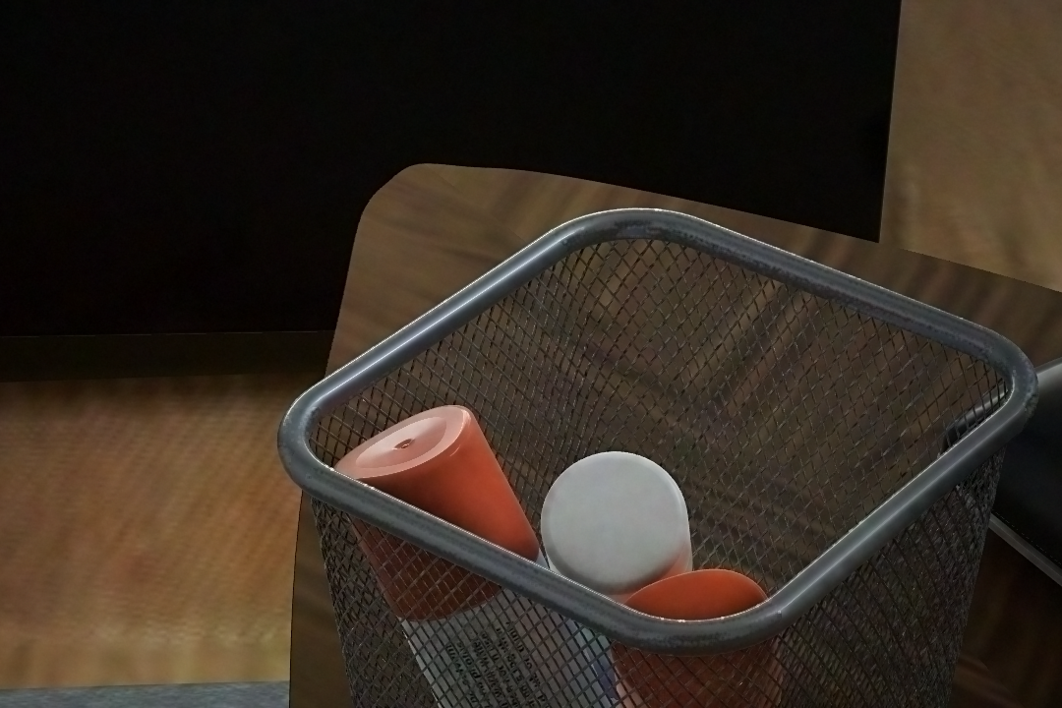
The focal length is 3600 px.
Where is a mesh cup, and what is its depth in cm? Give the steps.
Pixel: (706, 638)
Opposite edges: (279, 458), (1002, 458)
Apparent size = 1002 - 279 = 723 px
Real size ≈ 11.5 cm
Distance from the camera = focal length × real size / apparent size = 3600 × 11.5 / 723 = 57.3 cm
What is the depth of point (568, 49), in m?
2.270
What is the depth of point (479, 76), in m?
2.275
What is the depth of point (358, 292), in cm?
81.3
